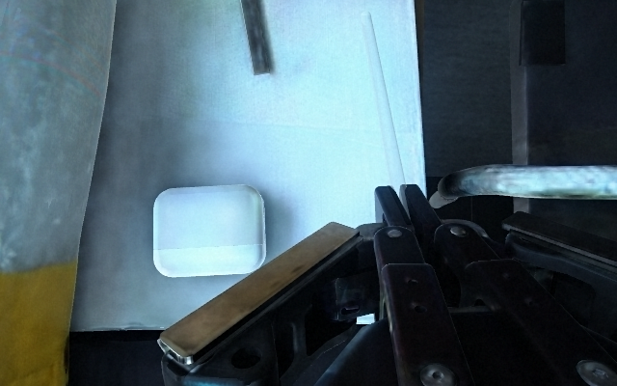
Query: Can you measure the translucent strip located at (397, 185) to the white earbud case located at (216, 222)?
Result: 9.2 centimetres
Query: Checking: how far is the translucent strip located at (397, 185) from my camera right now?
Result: 15.9 centimetres
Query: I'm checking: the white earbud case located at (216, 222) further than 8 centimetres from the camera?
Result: yes
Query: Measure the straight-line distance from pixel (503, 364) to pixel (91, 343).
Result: 20.4 centimetres
